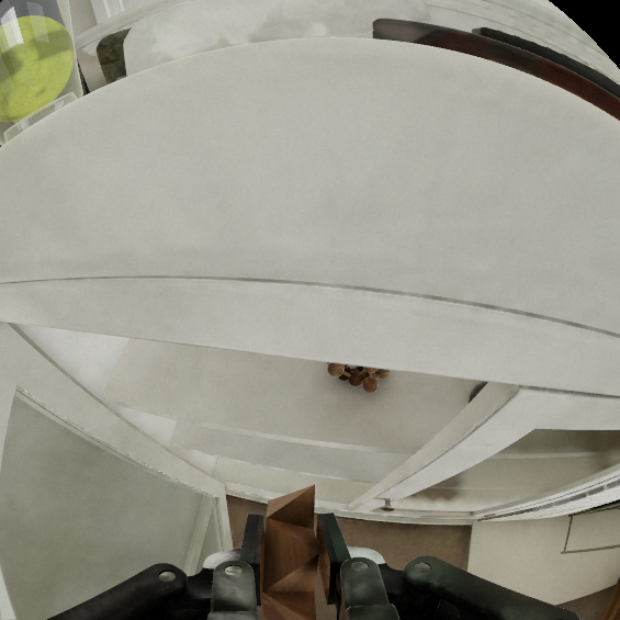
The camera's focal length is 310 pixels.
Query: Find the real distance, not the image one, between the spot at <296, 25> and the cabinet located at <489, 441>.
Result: 12.2 inches
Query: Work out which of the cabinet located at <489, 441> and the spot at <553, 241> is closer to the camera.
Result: The spot at <553, 241>
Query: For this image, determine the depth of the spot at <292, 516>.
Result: 4.2 inches
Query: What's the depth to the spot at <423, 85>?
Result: 2.2 inches
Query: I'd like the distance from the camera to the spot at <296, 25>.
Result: 4.4 inches
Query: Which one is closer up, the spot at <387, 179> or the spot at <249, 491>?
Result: The spot at <387, 179>
